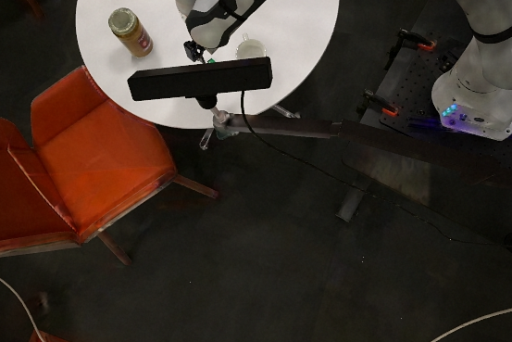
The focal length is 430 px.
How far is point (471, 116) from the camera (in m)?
1.037
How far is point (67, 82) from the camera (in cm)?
160.9
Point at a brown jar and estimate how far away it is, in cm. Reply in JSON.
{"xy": [137, 46], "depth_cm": 135.7}
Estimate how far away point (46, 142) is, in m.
1.740
